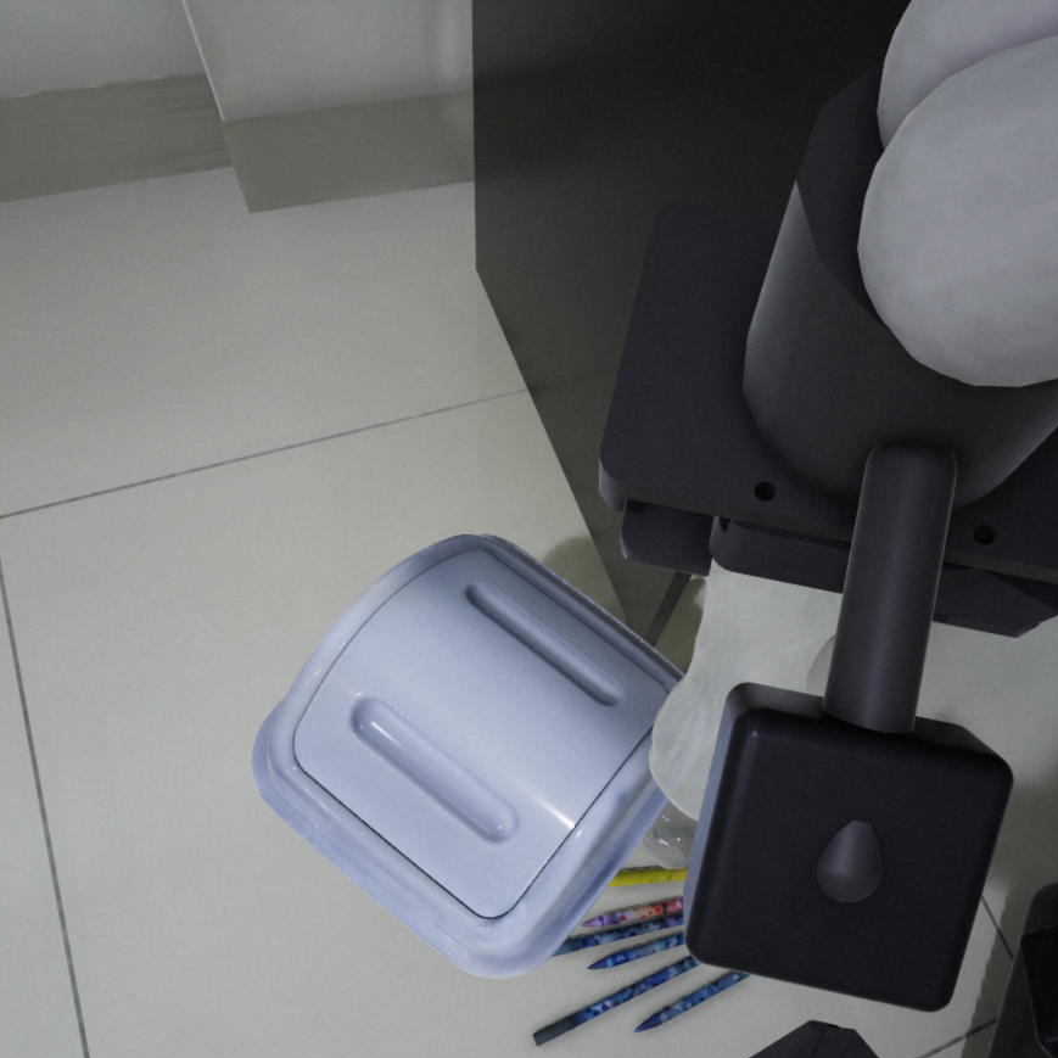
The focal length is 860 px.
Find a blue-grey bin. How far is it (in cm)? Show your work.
Position in the image: (518, 693)
Edge pixels: (328, 630), (625, 861)
Size in the image = √((625 - 328)² + (861 - 630)²) = 376 px
Physical size ≈ 17.1 cm
Distance = focal length × physical size / size in the image = 860 × 17.1 / 376 = 39.1 cm
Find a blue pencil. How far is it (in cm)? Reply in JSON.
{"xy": [554, 1028], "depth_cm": 56.6}
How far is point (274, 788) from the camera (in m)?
0.394
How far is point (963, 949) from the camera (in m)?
0.129
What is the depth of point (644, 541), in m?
0.184
